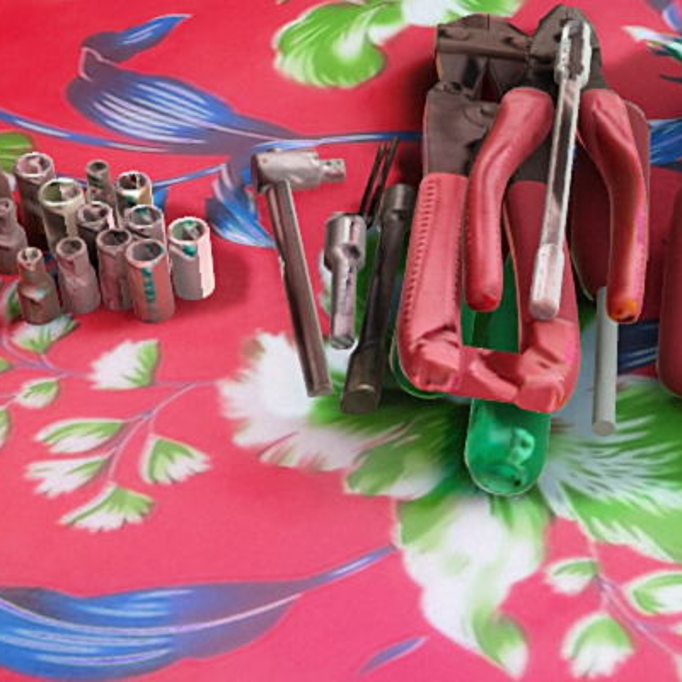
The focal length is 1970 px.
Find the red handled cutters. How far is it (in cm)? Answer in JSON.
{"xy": [628, 219], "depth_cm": 56.9}
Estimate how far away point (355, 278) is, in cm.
61.2
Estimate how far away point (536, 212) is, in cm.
59.2
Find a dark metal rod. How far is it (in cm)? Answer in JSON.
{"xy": [372, 333], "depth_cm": 58.9}
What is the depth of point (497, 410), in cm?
54.5
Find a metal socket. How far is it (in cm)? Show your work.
Pixel: (144, 288)
Opposite edges: (143, 238), (157, 323)
Apparent size = √((157 - 143)² + (323 - 238)²) = 86 px
Physical size ≈ 2.7 cm
Distance = focal length · physical size / apparent size = 1970 · 2.7 / 86 = 61.8 cm
